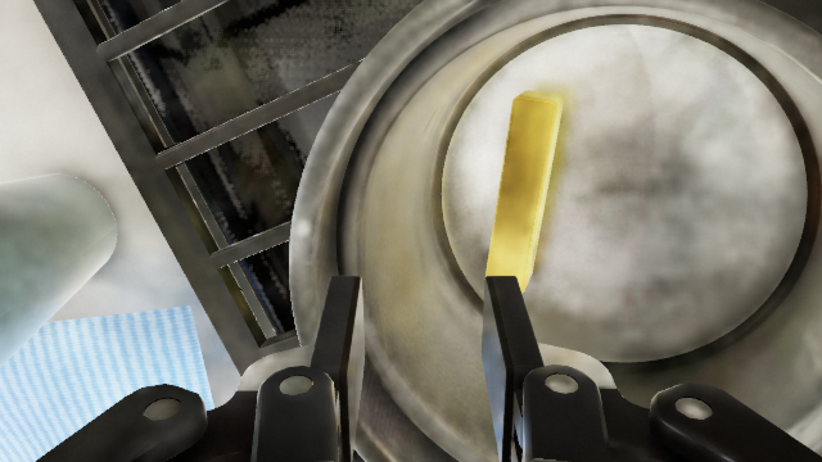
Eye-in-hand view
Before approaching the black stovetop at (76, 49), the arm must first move 14.5 cm to the left and 3.8 cm up.
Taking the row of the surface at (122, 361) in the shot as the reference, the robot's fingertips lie above it.
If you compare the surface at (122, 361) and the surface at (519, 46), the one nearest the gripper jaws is the surface at (519, 46).
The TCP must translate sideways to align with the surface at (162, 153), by 11.3 cm to the left.
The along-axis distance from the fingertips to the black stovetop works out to 15.8 cm.
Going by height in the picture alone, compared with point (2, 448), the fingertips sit higher.
